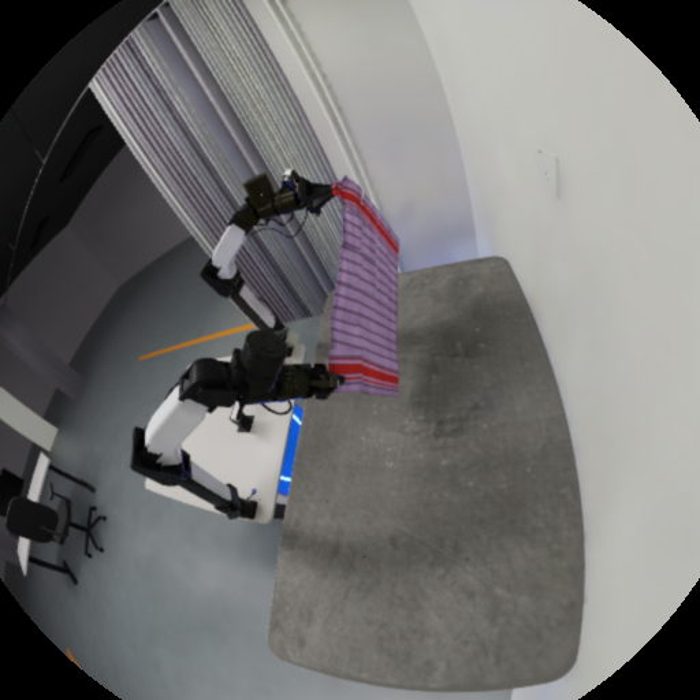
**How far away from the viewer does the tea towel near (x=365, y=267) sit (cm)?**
Depth: 64.0 cm.

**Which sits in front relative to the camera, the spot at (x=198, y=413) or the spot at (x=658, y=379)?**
The spot at (x=658, y=379) is the nearer one.

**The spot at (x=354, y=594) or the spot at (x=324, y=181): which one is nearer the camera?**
It looks like the spot at (x=354, y=594) is nearer.

